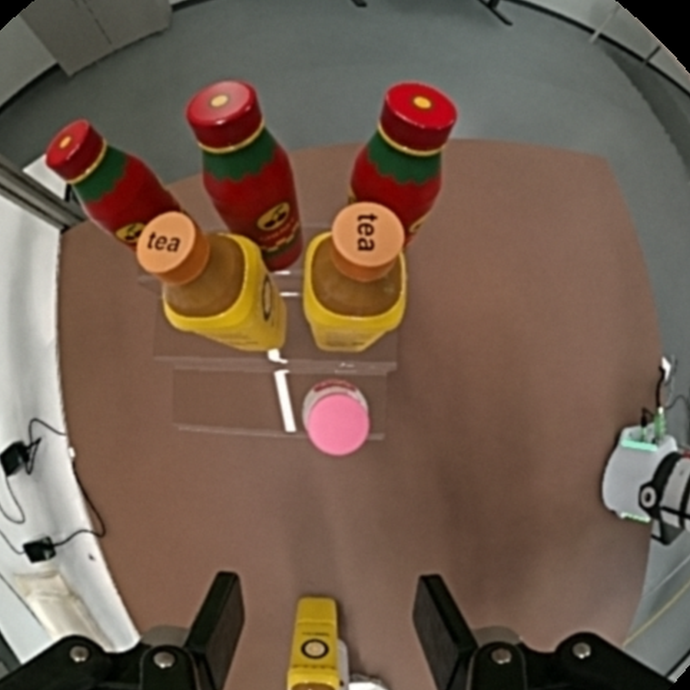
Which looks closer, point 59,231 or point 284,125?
point 59,231

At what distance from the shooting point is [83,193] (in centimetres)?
14.1

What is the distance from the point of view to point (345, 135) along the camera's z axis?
1269 mm

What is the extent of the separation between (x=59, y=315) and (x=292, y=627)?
67.2cm

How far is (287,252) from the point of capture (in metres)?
0.262

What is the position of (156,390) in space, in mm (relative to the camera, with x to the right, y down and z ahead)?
(-273, 62, 412)

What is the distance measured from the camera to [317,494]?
40.9cm

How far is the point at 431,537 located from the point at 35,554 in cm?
76.0

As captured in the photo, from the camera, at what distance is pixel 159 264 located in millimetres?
123

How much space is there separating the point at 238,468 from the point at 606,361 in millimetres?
648

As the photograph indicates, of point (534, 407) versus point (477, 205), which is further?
point (477, 205)

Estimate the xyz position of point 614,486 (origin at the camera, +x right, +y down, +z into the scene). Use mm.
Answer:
(492, 237, 400)

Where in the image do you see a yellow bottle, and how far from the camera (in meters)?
(231, 278), 0.164 meters

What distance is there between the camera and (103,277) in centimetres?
42.5

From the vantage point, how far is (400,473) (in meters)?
0.419

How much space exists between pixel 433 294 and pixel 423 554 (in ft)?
1.274

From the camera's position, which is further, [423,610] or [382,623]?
[382,623]

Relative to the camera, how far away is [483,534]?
1.362 feet
